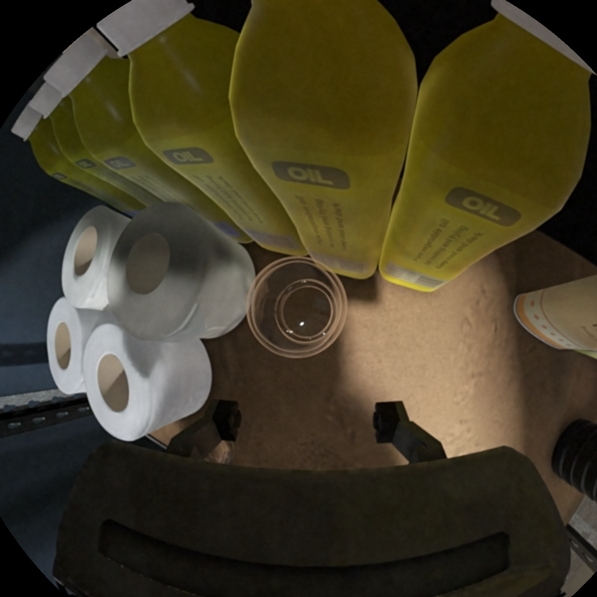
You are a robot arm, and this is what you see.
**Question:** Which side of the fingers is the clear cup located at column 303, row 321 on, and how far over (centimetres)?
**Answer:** 0.2 left

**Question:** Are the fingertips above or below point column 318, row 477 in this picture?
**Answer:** above

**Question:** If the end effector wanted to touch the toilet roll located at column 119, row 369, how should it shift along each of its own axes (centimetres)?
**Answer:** 18.7 left, 2.4 down and 5.3 forward

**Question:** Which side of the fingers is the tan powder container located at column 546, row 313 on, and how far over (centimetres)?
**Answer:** 19.9 right

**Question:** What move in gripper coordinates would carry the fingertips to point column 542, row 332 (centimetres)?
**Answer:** 22.3 right, 1.4 up and 5.8 forward

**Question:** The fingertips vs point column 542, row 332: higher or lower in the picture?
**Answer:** lower

